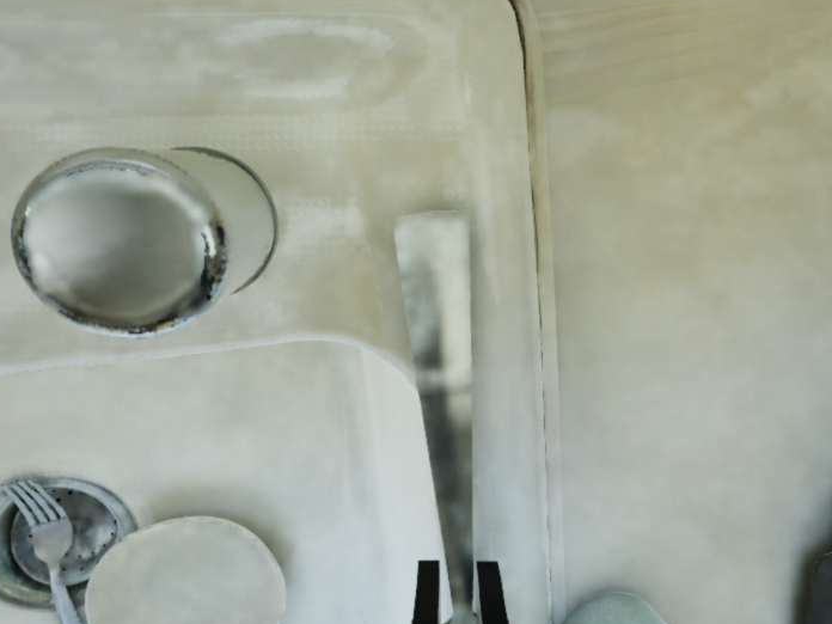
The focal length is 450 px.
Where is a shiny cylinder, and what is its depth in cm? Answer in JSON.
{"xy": [165, 226], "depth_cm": 9.0}
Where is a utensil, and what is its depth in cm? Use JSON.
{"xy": [53, 542], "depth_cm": 34.8}
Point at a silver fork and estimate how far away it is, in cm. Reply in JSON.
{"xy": [447, 411], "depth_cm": 12.7}
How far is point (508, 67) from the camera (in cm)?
14.7
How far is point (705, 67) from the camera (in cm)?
18.0
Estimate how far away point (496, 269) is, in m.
0.156
